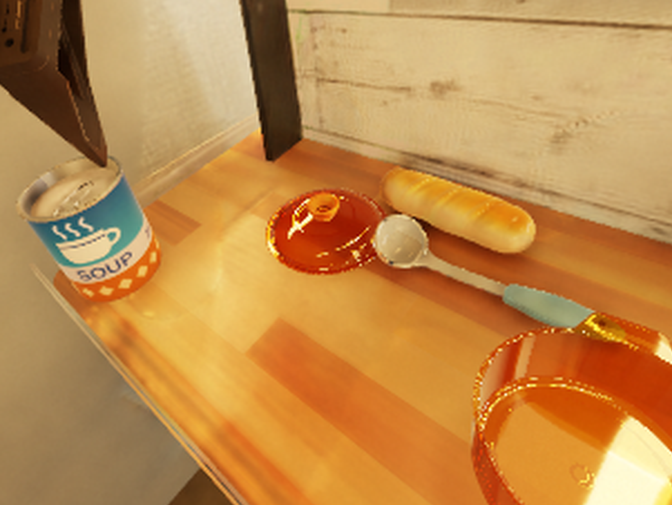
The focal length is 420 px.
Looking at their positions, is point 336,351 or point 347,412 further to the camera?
point 336,351

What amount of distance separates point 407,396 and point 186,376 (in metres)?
0.117

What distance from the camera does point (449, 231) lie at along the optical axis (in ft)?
0.948

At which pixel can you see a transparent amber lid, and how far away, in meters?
[298, 237], 0.281 meters

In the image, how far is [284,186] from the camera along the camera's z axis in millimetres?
345

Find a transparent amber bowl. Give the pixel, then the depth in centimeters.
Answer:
(565, 416), 21.4 centimeters

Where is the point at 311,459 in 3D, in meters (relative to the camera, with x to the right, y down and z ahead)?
(-0.016, 0.091, 0.205)

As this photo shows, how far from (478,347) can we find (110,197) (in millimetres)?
222

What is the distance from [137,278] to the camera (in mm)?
272

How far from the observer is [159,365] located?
23.9 cm

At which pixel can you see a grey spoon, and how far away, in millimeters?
(398, 244), 285 millimeters

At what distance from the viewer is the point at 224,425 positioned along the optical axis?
0.708 feet

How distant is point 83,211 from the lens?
0.220 m

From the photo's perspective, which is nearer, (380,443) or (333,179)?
(380,443)

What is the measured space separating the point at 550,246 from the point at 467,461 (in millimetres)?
141

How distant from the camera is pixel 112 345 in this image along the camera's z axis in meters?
0.249

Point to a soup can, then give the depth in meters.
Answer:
[85, 211], 0.221 meters

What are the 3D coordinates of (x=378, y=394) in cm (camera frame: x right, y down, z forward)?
(1.5, 6.7, 22.5)

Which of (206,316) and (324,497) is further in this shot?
(206,316)

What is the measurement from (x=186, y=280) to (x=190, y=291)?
11 millimetres

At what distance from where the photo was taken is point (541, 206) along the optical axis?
0.307 metres
